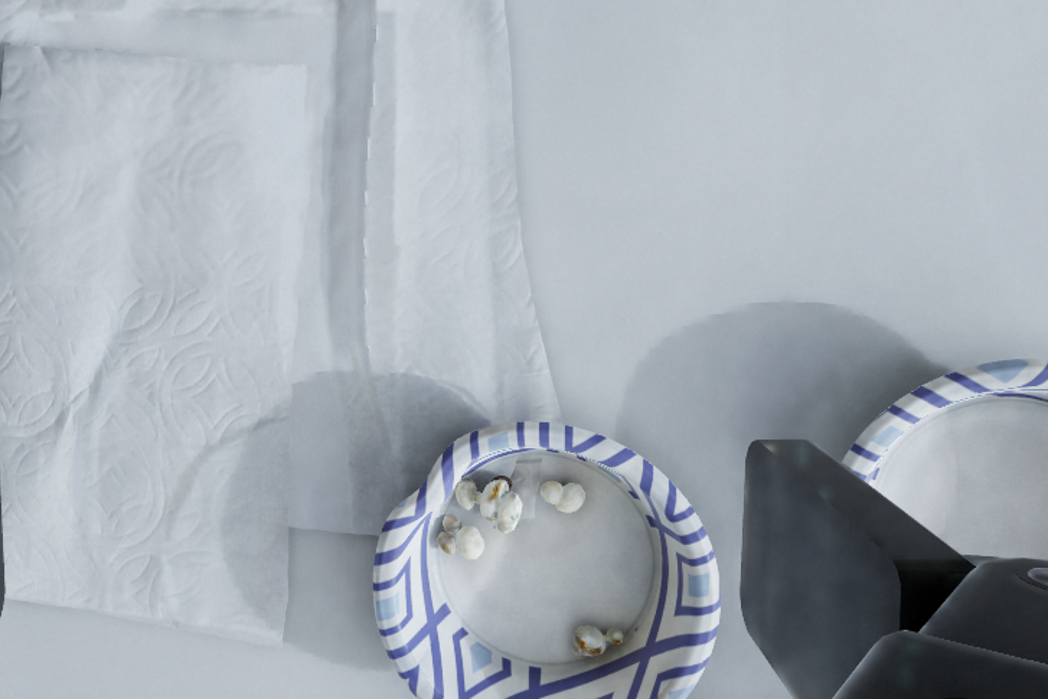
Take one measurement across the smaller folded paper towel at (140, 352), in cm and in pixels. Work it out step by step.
Physical size ~ 28.0 cm
Edge pixels: (124, 617), (160, 56)
Size in pixels = sqrt((160 - 124)**2 + (617 - 56)**2) = 562 px
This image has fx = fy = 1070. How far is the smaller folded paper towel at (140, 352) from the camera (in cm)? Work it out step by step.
Distance from the camera = focal length * physical size / size in pixels = 1070 * 28.0 / 562 = 53.3 cm
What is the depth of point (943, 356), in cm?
45.7
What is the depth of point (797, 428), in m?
0.471
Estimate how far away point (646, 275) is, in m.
0.476
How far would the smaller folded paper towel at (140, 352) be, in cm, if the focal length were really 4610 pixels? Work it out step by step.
Distance from the camera = focal length * physical size / size in pixels = 4610 * 28.0 / 562 = 229.7 cm
